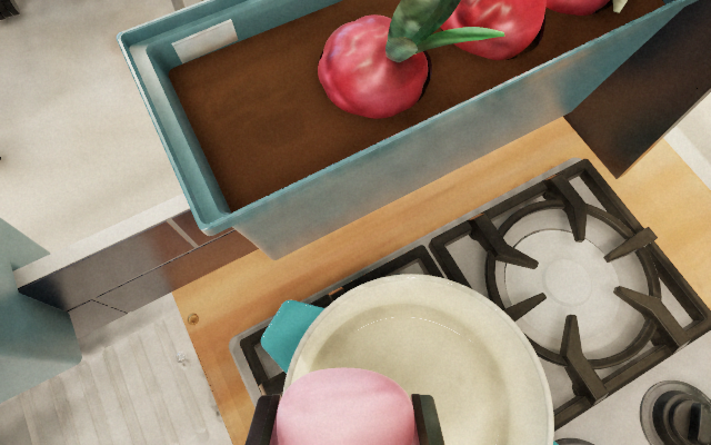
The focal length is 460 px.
direct distance the spot at pixel (626, 312)–the radish located at (377, 79)	23.9 cm
the radish located at (377, 79) z-depth	19.4 cm
camera depth of the spot at pixel (377, 404)	12.6 cm
the spot at pixel (311, 427)-to-spot at pixel (626, 312) depth gap	18.6 cm
the spot at pixel (39, 167) to the spot at pixel (377, 404) straight line	113.0 cm
nearer of the spot at pixel (666, 121) and the spot at pixel (10, 97)	The spot at pixel (666, 121)
